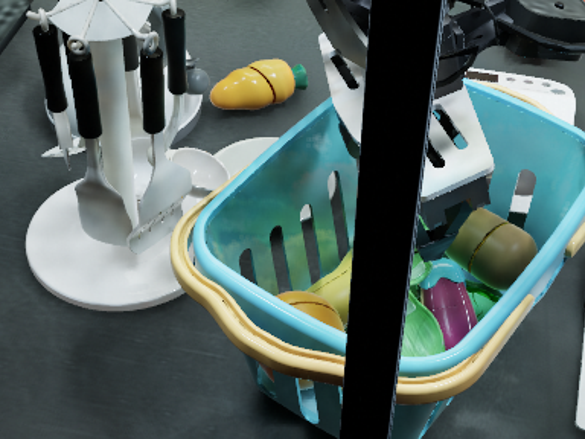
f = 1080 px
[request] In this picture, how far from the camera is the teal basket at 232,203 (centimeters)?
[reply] 63.0
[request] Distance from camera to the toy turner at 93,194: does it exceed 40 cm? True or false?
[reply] True
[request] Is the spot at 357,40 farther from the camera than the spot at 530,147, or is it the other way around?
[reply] spot at 530,147
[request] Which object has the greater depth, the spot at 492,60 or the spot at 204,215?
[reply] spot at 492,60
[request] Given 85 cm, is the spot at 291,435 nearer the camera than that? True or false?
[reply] True
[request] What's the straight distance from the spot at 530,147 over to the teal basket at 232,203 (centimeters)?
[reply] 20.6
